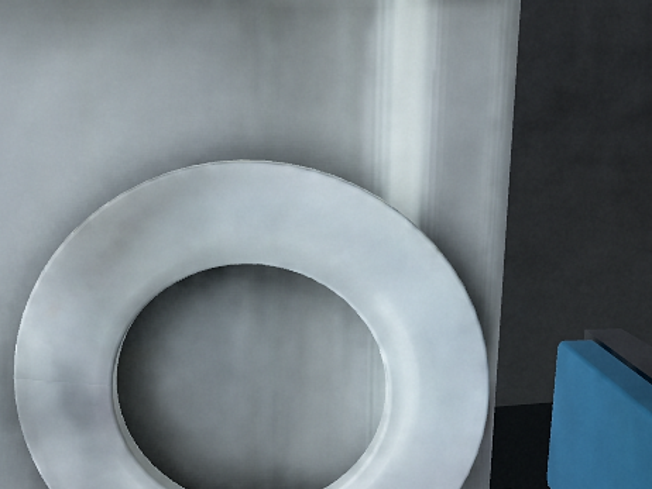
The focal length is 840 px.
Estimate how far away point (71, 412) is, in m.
0.094
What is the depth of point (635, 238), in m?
0.607
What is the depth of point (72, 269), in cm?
8.9
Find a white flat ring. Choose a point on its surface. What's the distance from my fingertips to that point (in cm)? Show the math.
Where the fingertips would meet: at (255, 417), depth ≈ 8.6 cm
White flat ring: at (116, 485), depth ≈ 9.6 cm
Forward = object depth - fingertip depth = 9.6 - 8.6 = 1.0 cm
Right of the fingertips ≈ -1.6 cm
Down from the fingertips ≈ 0.9 cm
Straight-line distance = √(forward² + right² + down²) = √(1.0² + (-1.6)² + 0.9²) = 2.1 cm
